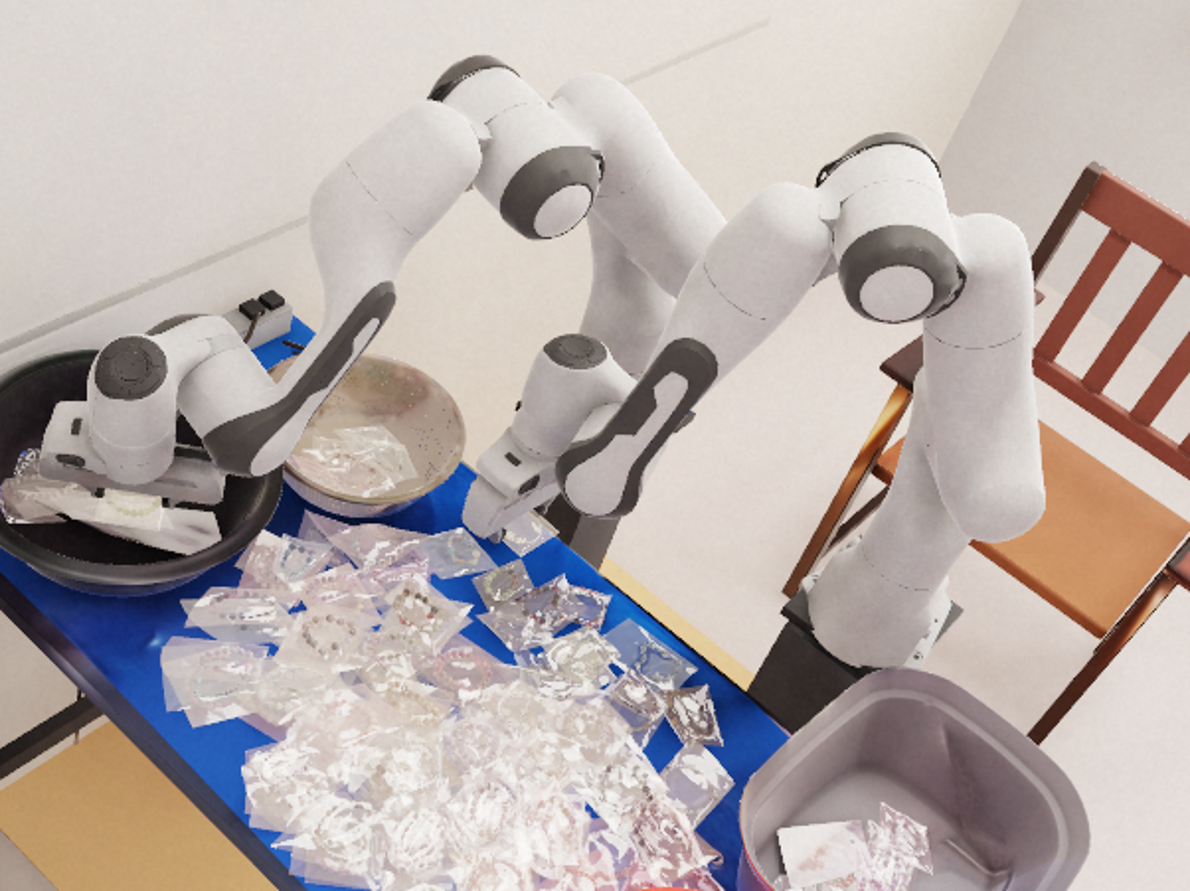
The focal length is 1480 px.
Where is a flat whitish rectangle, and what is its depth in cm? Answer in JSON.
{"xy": [807, 850], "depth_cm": 164.2}
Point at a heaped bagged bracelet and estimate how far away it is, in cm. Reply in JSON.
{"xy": [281, 674], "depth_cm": 159.4}
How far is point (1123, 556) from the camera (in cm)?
277.2
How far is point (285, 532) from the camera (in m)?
1.791
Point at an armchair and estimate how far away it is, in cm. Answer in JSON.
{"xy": [1098, 512], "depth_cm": 284.1}
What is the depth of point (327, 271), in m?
1.463
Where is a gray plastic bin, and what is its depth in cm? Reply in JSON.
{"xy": [825, 773], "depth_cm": 169.8}
